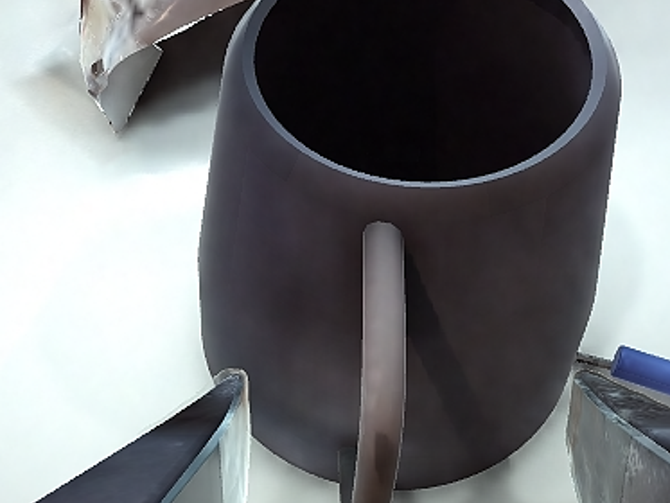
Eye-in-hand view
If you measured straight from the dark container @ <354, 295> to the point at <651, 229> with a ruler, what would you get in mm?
219

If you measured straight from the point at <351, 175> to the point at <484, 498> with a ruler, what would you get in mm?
173

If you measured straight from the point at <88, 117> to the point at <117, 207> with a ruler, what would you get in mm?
67

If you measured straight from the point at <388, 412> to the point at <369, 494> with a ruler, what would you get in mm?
25

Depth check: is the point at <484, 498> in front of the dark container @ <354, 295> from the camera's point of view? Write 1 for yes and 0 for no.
0

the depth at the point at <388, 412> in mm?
162

